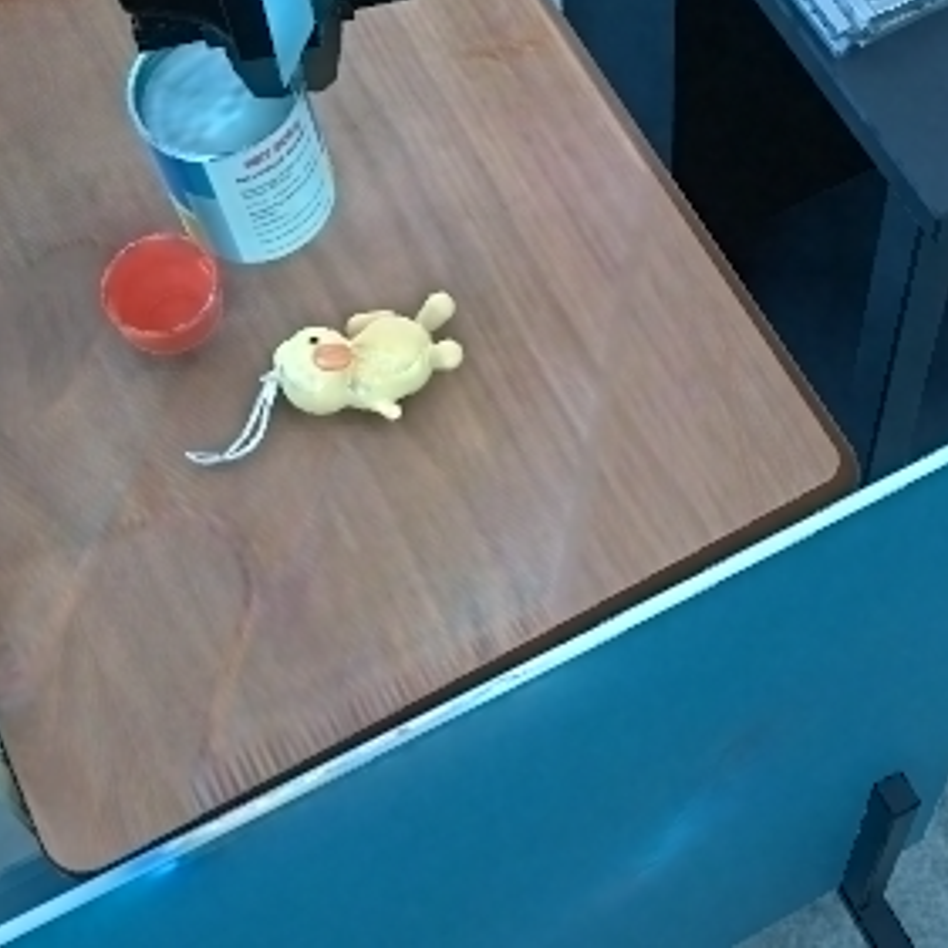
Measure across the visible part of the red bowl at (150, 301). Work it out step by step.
True size ≈ 5.0 cm
Edge pixels: (161, 232), (161, 353)
Size in the image = 353 - 232 = 121 px
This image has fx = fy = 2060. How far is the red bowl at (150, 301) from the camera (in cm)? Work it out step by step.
Distance = focal length * true size / size in the image = 2060 * 5.0 / 121 = 85.1 cm
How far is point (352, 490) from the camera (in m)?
0.799
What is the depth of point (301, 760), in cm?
74.6
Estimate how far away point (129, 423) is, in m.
0.818
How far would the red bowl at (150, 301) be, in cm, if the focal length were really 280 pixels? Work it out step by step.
Distance = focal length * true size / size in the image = 280 * 5.0 / 121 = 11.6 cm
